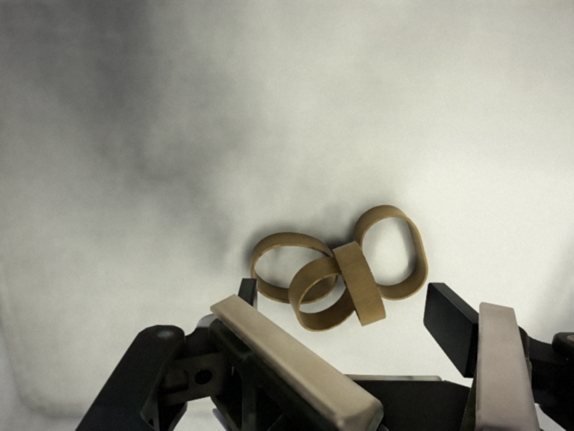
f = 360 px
Ranking the surface at (133, 407) and the wide brown rubber band at (356, 280) by depth, the farther comes out as the wide brown rubber band at (356, 280).
Comparing how far the surface at (325, 333) and the surface at (302, 72) are from the camera, the farther is the surface at (325, 333).
In this image, the depth of the surface at (377, 185) is roughly 17.9 centimeters.
The distance between the lens and the surface at (310, 246) is 17.6 centimeters.
The surface at (443, 174) lies at roughly 18.0 centimeters from the camera.
